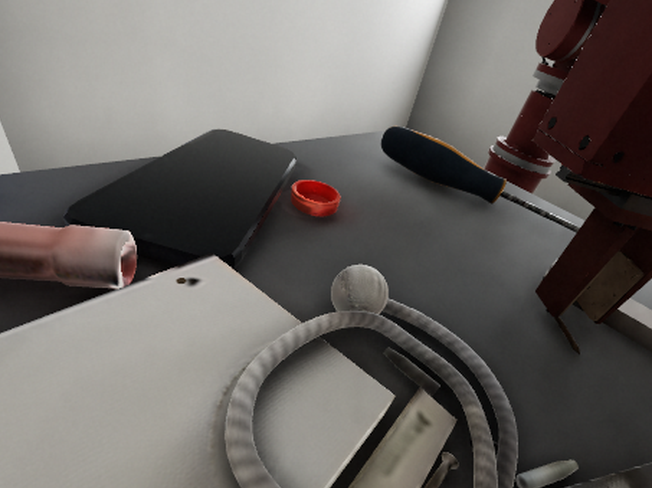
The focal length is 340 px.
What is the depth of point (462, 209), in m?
0.316
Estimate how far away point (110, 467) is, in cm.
8.5
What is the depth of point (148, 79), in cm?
143.7
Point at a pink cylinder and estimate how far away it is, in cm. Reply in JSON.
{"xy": [48, 256], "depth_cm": 12.3}
